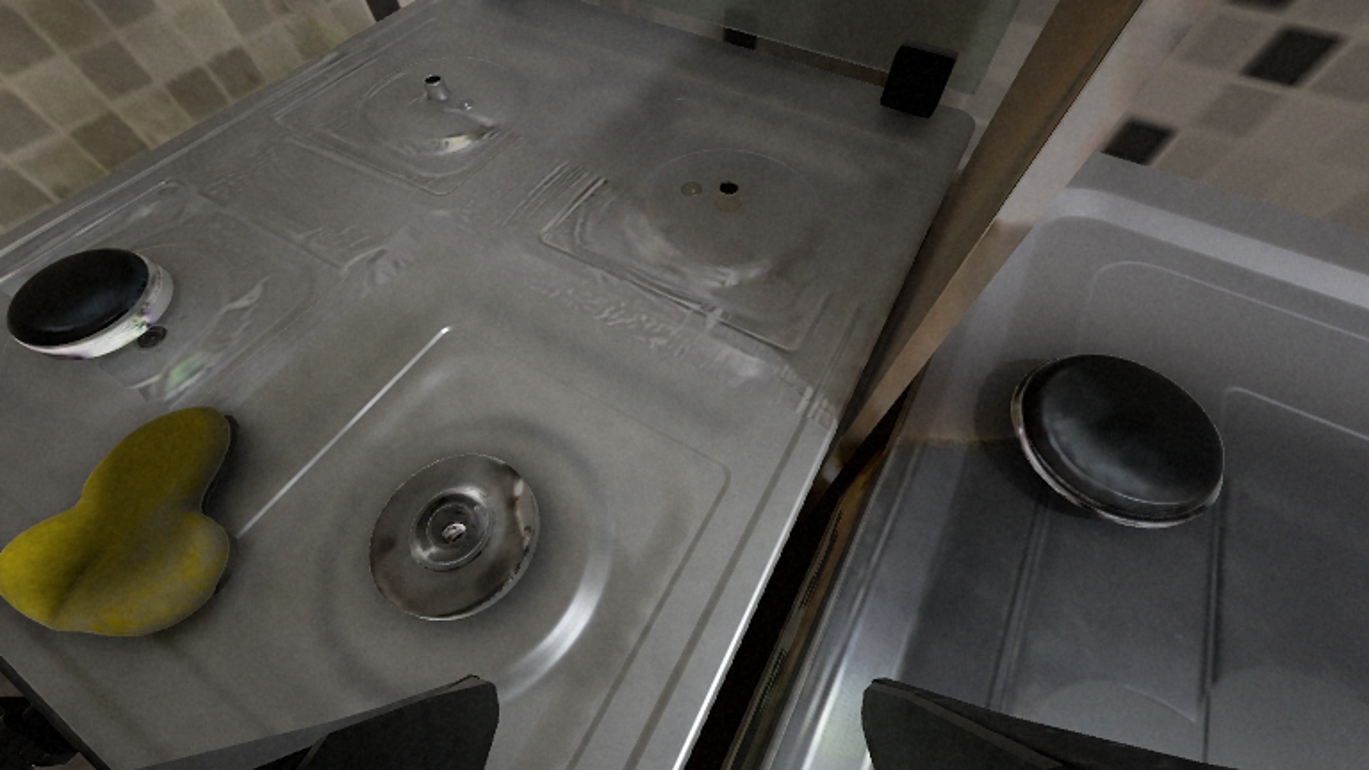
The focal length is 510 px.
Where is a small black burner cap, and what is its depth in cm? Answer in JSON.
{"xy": [49, 309], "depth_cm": 26.5}
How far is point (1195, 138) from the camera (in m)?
0.354
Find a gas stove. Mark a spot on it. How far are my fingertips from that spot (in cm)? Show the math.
Where the fingertips would meet: pixel (675, 672), depth ≈ 10.5 cm
Gas stove: pixel (512, 109), depth ≈ 40.5 cm
Ahead = object depth − fingertip depth = 40.5 − 10.5 = 30.0 cm
Right of the fingertips ≈ -13.4 cm
Down from the fingertips ≈ -27.6 cm
Straight-line distance = √(ahead² + right² + down²) = √(30.0² + (-13.4)² + (-27.6)²) = 42.9 cm
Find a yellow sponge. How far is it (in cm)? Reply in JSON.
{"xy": [145, 501], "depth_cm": 22.2}
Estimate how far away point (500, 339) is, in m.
0.285
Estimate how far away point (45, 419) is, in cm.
26.7
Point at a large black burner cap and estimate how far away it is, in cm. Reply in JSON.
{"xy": [1109, 401], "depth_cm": 24.2}
